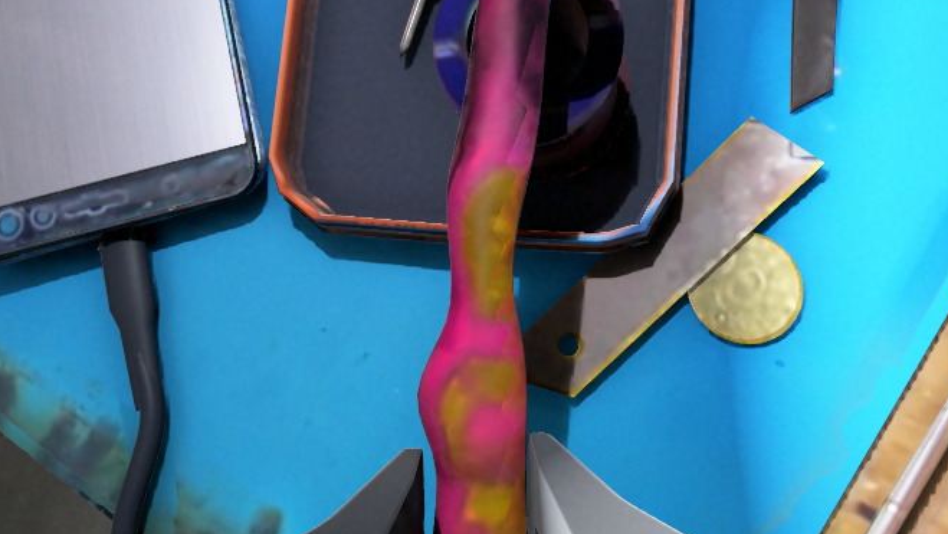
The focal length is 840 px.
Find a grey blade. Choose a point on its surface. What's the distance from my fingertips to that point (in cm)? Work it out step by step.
Where the fingertips would meet: at (476, 479), depth ~ 12.4 cm
Grey blade: at (738, 166), depth ~ 18.1 cm
Ahead = object depth - fingertip depth = 18.1 - 12.4 = 5.7 cm
Right of the fingertips ~ 5.7 cm
Down from the fingertips ~ -5.1 cm
Straight-line distance = sqrt(ahead**2 + right**2 + down**2) = sqrt(5.7**2 + 5.7**2 + (-5.1)**2) = 9.5 cm
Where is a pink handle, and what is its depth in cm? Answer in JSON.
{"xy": [482, 387], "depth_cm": 11.9}
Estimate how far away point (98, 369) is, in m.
0.198
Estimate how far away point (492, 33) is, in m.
0.132
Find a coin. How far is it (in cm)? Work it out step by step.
Pixel: (768, 304)
Opposite edges: (713, 332), (792, 258)
Size in the image = sqrt((792 - 713)**2 + (332 - 258)**2) = 108 px
Real size ~ 2.3 cm
Distance = focal length * real size / size in the image = 840 * 2.3 / 108 = 17.9 cm
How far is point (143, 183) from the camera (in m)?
0.192
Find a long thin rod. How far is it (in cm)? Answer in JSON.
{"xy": [914, 490], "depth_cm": 16.6}
